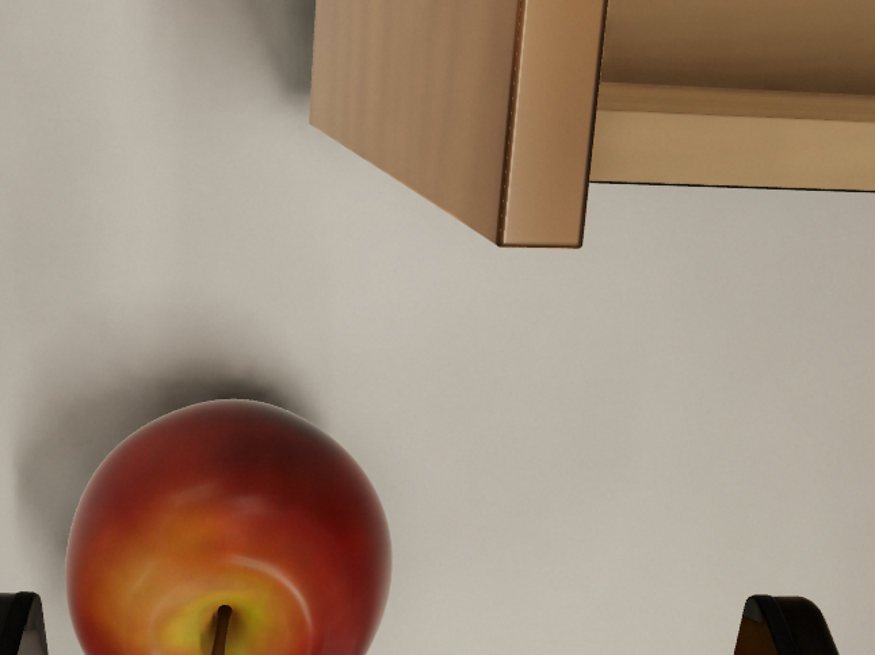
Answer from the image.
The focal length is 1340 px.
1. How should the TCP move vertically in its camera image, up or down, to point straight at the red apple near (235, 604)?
Down.
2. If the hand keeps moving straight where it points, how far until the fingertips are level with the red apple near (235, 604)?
12.4 centimeters.
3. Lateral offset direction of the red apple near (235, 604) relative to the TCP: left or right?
Left.
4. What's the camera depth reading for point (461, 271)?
38.1 centimeters.
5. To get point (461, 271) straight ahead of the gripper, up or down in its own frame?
Down.
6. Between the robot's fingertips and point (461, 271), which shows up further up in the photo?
Point (461, 271).
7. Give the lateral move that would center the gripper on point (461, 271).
3.2 centimeters right.
